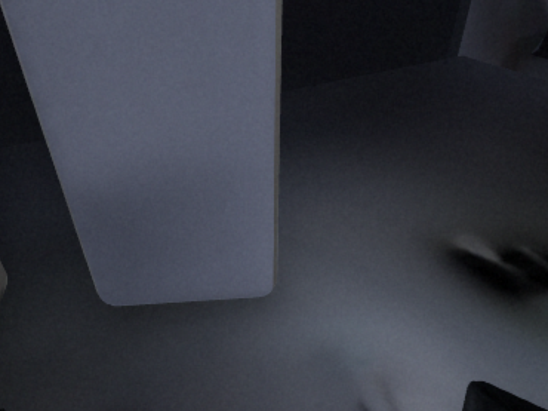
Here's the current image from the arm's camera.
Prompt: I'd like the distance from the camera to point (57, 134). (Unit: centimeters) Digits only.
Response: 12.0

Prompt: I'd like the distance from the camera to point (248, 147). (Unit: centimeters) Digits only.
Response: 13.0

Prompt: I'd like the distance from the camera to point (172, 132). (Unit: centimeters) Digits only.
Response: 12.4

Prompt: I'd like the distance from the camera to point (125, 143). (Unit: centimeters) Digits only.
Response: 12.4

